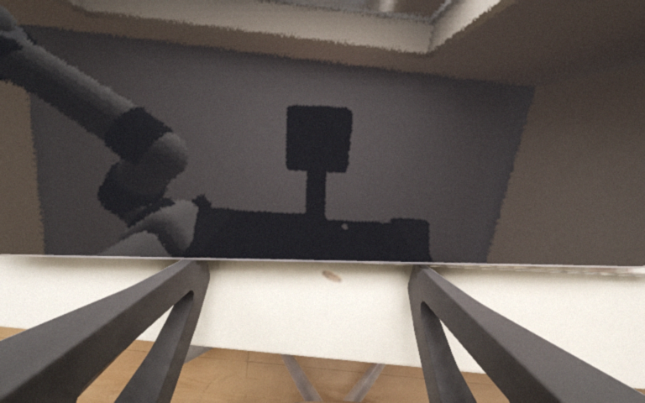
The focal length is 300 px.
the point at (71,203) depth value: 9.7 cm
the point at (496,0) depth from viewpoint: 8.6 cm
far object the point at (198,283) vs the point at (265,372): The point at (265,372)
